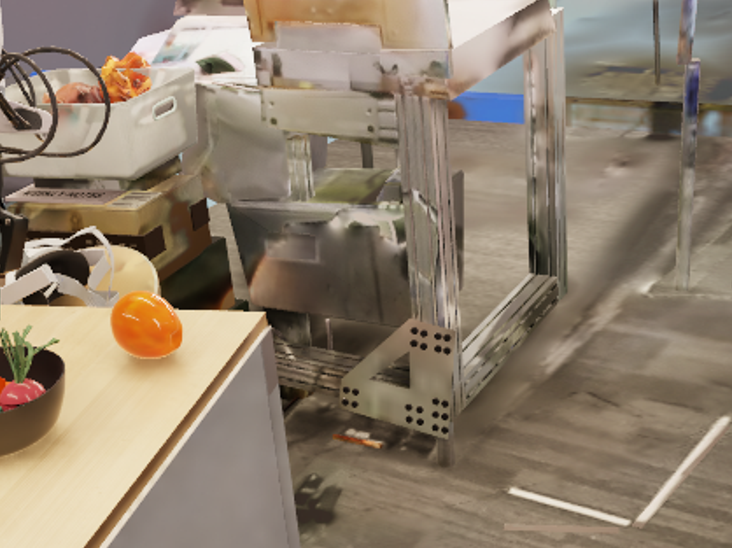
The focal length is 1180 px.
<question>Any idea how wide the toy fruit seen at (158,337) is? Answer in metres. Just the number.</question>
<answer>0.08</answer>
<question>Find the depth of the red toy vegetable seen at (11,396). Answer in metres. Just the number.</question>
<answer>1.23</answer>
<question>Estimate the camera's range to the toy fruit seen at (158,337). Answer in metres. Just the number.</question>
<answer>1.35</answer>
